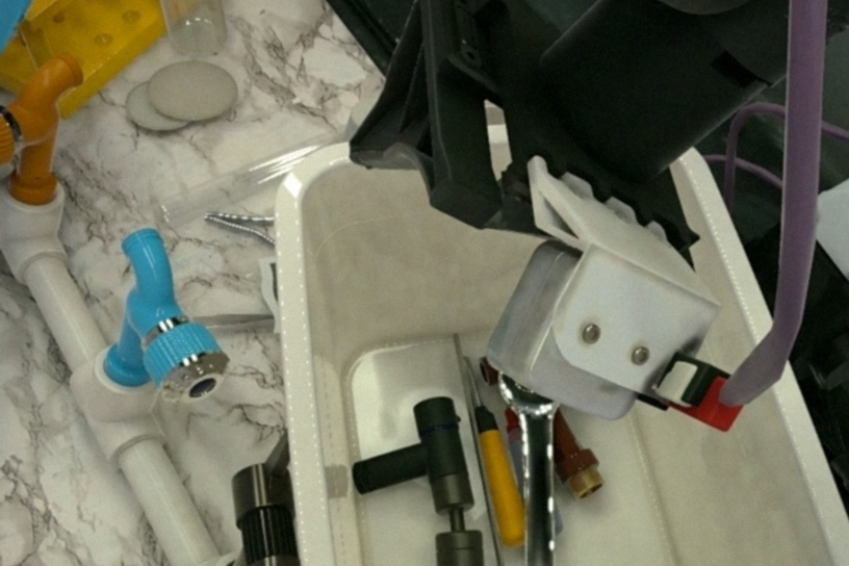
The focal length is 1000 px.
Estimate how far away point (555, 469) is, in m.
0.61
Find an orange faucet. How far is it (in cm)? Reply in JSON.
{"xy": [39, 109], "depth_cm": 58.3}
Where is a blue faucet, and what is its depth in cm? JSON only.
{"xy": [170, 356], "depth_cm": 50.9}
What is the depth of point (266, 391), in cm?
64.1
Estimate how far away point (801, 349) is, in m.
0.53
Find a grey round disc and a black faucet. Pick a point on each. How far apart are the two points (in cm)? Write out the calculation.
Grey round disc: pixel (180, 85), depth ~ 75.7 cm
Black faucet: pixel (433, 454), depth ~ 58.5 cm
Gap in the image plane ~ 32.8 cm
Depth gap = 75.7 - 58.5 = 17.2 cm
Distance = sqrt(gap in the image plane**2 + depth gap**2) = sqrt(32.8**2 + 17.2**2) = 37.0 cm
